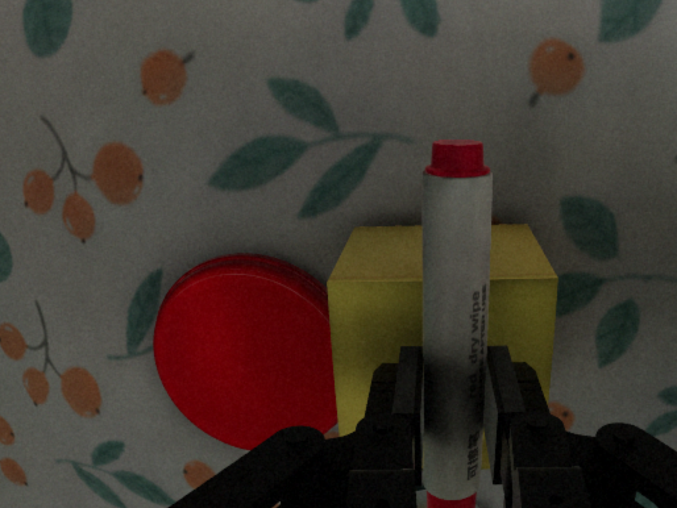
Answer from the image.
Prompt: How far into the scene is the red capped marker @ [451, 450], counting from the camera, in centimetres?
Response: Somewhere near 15.7 cm.

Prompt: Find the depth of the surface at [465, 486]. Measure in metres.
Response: Approximately 0.162 m.

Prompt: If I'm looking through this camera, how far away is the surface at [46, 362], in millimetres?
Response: Maybe 294 mm.

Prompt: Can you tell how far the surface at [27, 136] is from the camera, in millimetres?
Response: Somewhere near 258 mm.

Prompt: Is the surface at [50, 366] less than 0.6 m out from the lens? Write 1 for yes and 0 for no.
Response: 1

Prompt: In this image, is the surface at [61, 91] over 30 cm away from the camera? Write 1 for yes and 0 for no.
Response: 0

